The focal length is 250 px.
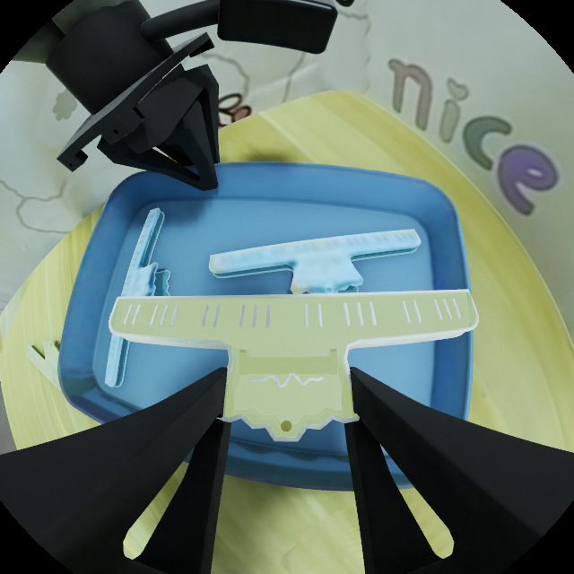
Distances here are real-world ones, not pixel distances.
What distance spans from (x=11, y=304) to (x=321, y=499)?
417 millimetres

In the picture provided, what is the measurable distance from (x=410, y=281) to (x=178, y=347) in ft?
0.53

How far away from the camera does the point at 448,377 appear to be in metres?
0.12

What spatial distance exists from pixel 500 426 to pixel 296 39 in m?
0.25

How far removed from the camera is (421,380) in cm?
13.0

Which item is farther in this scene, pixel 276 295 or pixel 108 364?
pixel 108 364

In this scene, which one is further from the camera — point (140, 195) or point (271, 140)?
point (271, 140)

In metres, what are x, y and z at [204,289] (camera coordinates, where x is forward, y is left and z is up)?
(0.160, 0.056, -0.002)

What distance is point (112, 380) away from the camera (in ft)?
0.44

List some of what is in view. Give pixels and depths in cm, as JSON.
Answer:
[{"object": "blue bag clip", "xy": [317, 258], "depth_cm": 14.9}, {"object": "clear yellow bag clip", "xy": [308, 334], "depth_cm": 7.5}]

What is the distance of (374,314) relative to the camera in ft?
0.25

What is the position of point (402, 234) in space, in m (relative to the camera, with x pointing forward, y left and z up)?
(0.155, -0.080, 0.036)

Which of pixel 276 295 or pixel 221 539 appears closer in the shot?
pixel 276 295

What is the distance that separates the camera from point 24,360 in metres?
0.16

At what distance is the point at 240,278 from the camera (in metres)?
0.16

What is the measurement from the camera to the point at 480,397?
12.3 cm

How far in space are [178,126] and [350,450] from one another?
0.481ft

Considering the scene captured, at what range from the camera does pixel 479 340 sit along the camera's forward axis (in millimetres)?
135
